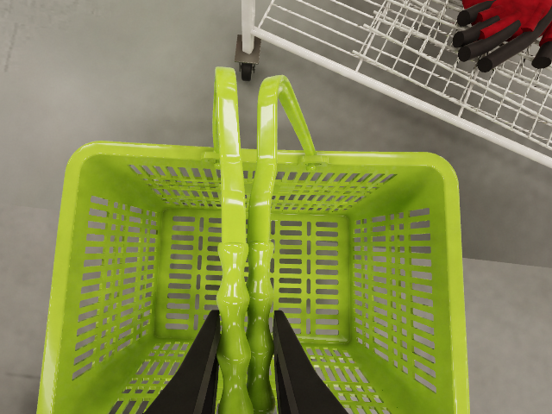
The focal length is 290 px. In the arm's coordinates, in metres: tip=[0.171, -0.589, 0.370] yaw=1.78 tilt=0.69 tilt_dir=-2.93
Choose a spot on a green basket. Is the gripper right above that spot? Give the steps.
Green basket: at (84, 179)
Going straight down, the gripper lands at: (247, 266)
Offset right in the image ≈ -0.149 m
Offset up in the image ≈ 0.090 m
Image right, in the arm's axes = (cos(yaw), sin(yaw)) = (cos(1.78), sin(1.78)) = (-0.208, 0.978)
Image up, in the arm's axes = (-sin(yaw), cos(yaw)) = (-0.978, -0.208)
Move = offset right × image right + offset up × image up = -0.149 × (-0.208, 0.978) + 0.090 × (-0.978, -0.208) = (-0.057, -0.164) m
Target = tip + move = (0.171, -0.589) + (-0.057, -0.164) = (0.114, -0.753) m
Length of the move = √((-0.057)² + (-0.164)²) = 0.174 m
Lined up (within 0.02 m)? 0.174 ≥ 0.02, so no
